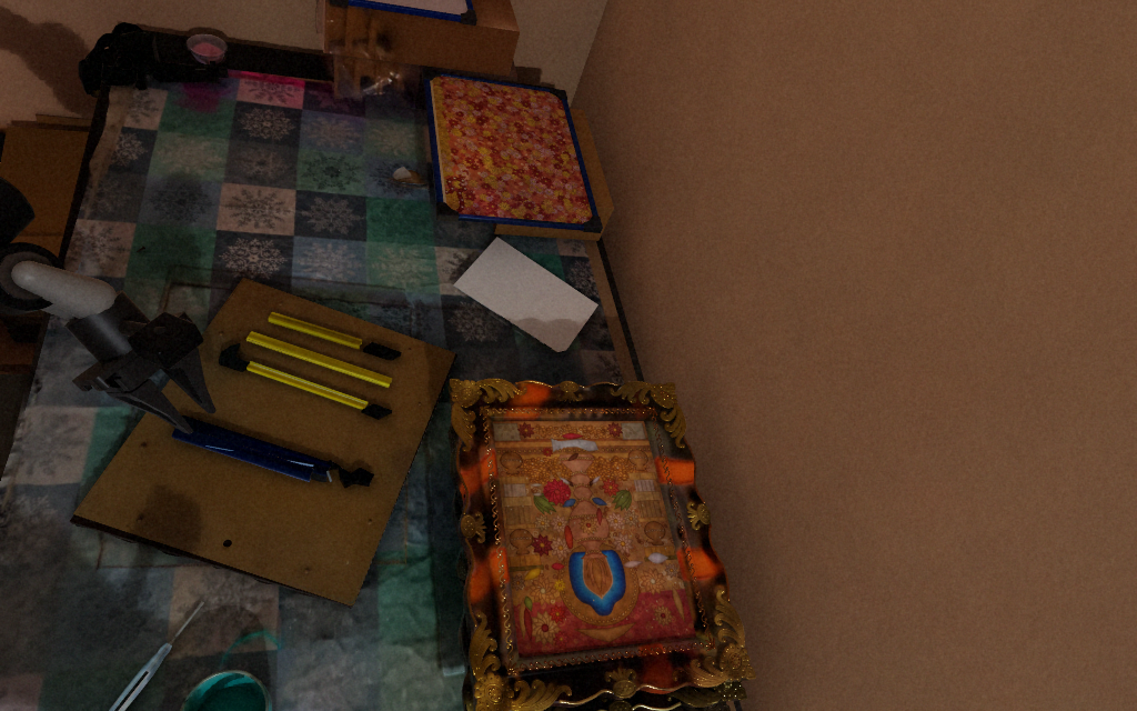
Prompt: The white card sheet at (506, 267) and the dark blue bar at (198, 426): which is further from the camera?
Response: white card sheet

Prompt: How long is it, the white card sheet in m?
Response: 0.190

